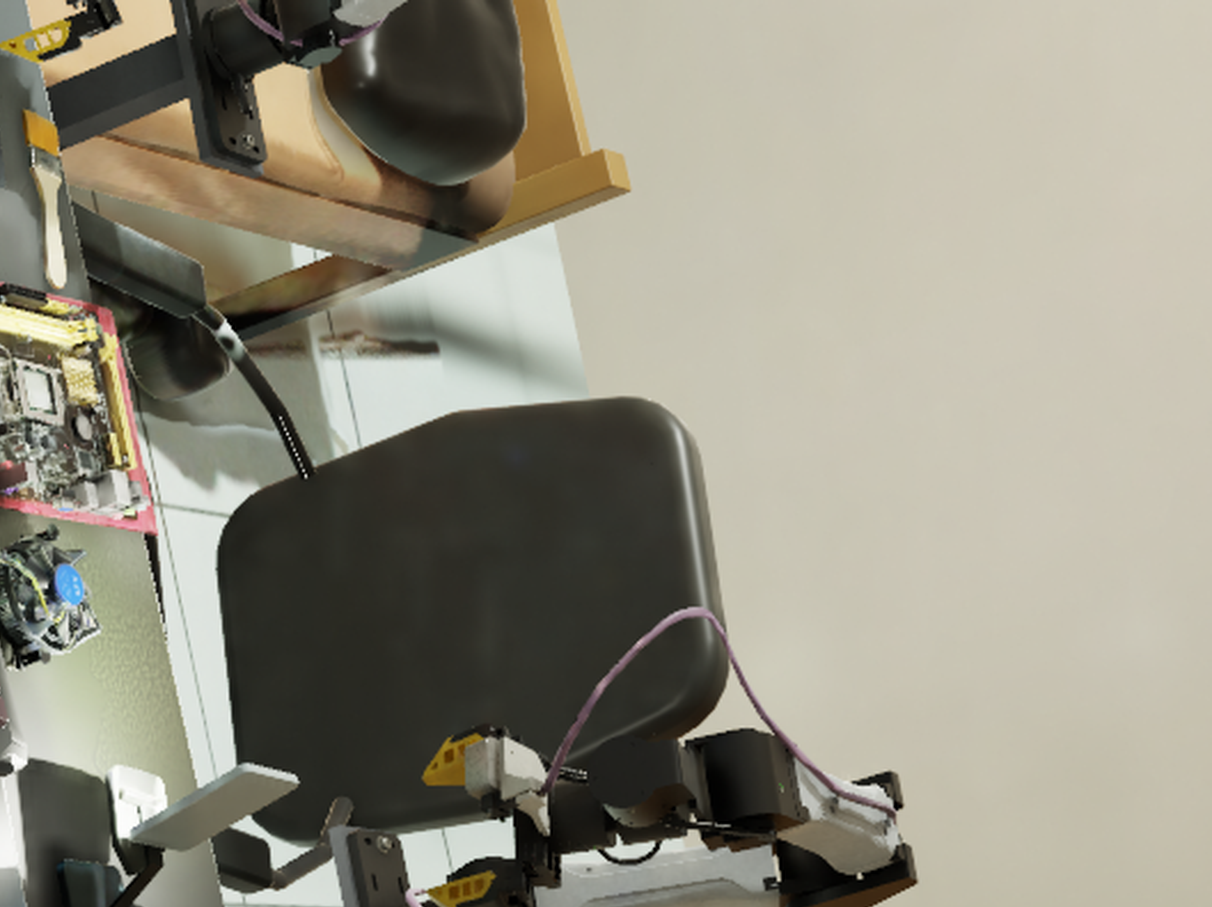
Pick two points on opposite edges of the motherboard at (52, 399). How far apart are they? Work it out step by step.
Physical span ≈ 18.0 cm
Endpoints: (30, 288), (74, 510)
Span in the image = √((74 - 30)² + (510 - 288)²) = 226 px
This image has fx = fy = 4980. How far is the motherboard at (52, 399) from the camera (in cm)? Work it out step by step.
Distance = focal length · physical span / span in the image = 4980 · 18.0 / 226 = 396.6 cm
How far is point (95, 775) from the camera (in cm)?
380.3
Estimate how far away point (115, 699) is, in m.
3.858
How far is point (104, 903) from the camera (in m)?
3.746
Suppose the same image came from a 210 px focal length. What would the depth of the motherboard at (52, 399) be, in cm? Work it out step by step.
Distance = focal length · physical span / span in the image = 210 · 18.0 / 226 = 16.7 cm
